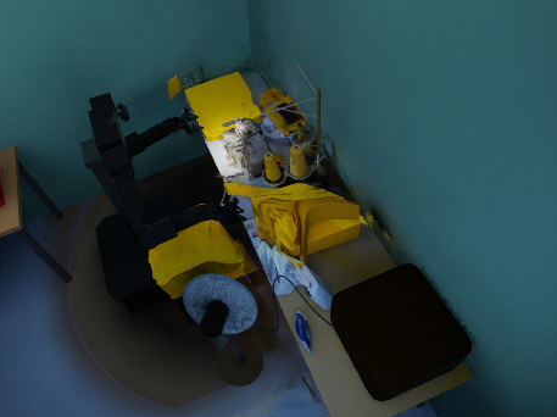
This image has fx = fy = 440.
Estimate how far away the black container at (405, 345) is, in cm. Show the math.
Actual size ≈ 40.5 cm
Opposite edges: (348, 354), (445, 305)
Size in the image = sqrt((445 - 348)^2 + (354 - 305)^2) = 109 px
Distance from the camera = focal length * actual size / size in the image = 440 * 40.5 / 109 = 163.5 cm
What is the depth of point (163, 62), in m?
2.759
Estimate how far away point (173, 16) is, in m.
2.559
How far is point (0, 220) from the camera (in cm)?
241.8
